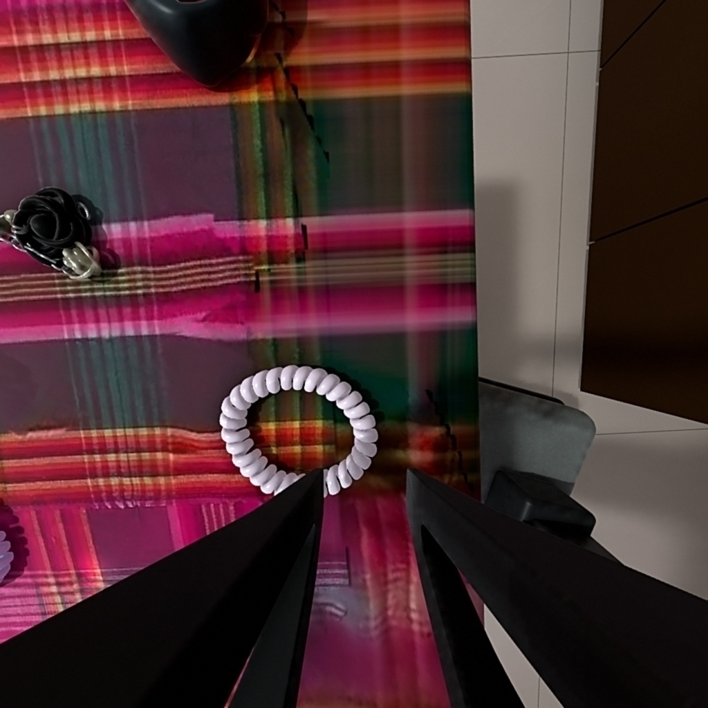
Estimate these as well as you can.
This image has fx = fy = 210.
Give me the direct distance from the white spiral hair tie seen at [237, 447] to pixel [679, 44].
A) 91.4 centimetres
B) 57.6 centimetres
A
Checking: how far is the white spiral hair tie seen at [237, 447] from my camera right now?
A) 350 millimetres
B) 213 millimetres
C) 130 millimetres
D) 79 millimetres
D
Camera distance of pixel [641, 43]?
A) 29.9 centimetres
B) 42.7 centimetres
B
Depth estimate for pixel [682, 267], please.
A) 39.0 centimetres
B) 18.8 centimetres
A
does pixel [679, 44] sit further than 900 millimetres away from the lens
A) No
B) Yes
A
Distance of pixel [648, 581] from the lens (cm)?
2.1 centimetres
